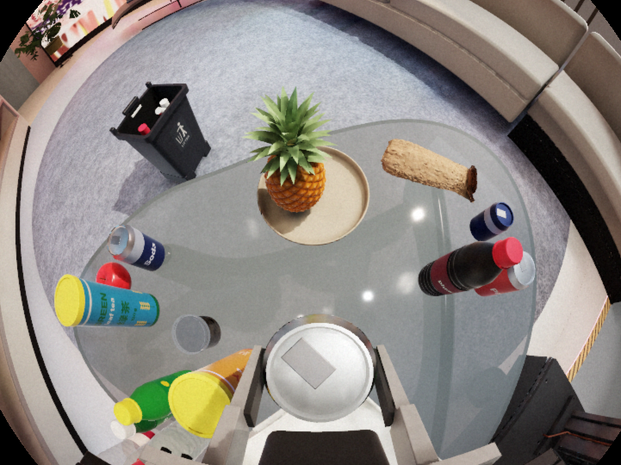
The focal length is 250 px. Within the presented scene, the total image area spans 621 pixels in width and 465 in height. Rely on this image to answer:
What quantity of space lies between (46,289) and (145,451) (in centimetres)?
155.9

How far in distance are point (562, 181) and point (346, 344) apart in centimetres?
151.1

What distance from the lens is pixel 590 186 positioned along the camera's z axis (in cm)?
64.5

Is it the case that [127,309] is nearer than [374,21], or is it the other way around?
[127,309]

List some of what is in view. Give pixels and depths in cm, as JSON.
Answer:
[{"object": "tea caddy", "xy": [77, 306], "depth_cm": 19.8}, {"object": "black bin", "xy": [183, 146], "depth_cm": 76.4}, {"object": "orange pineapple", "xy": [289, 182], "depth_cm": 33.5}, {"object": "can", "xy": [301, 368], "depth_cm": 10.1}, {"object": "short dark container", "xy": [209, 321], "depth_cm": 35.4}]

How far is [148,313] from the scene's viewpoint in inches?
13.80

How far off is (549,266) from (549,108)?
72.3cm

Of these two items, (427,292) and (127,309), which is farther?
(427,292)

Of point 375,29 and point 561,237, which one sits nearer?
point 561,237

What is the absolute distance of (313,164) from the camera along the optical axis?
0.338 metres

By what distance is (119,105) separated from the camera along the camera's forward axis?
112.7cm

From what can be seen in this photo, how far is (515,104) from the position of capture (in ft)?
2.588

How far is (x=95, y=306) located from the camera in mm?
229

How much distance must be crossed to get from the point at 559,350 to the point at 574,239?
23.84 inches

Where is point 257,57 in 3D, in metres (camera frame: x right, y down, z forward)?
(-0.316, -1.016, 1.175)

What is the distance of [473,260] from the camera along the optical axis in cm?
24.2

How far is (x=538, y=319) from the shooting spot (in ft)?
2.305

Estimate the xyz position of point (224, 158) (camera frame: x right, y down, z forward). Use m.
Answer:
(-0.351, -0.303, 0.941)
